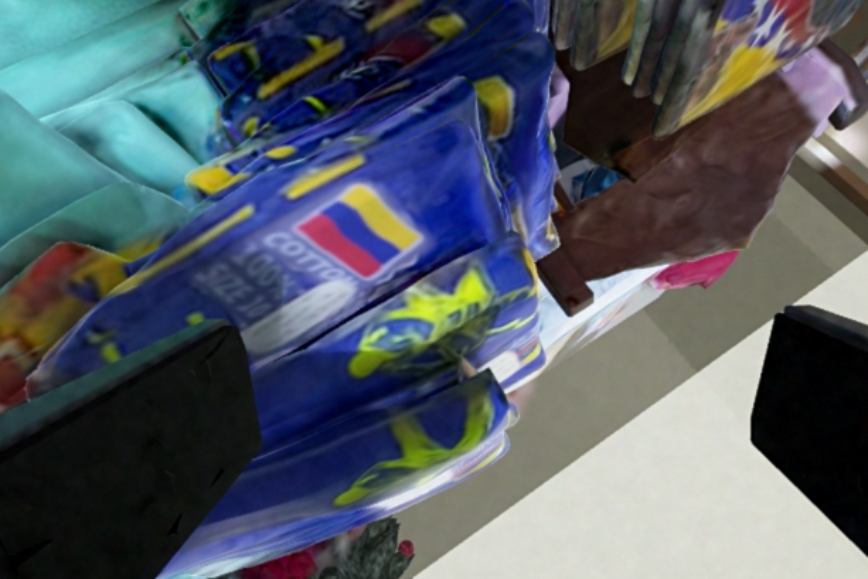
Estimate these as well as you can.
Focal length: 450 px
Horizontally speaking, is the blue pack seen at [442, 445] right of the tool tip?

No

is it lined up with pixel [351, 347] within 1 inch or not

No

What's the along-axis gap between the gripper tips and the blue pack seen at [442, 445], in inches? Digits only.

2.8

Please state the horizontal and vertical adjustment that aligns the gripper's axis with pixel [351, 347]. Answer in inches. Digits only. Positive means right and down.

-1.9, 0.9

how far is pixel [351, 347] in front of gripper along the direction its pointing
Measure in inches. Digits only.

3.1

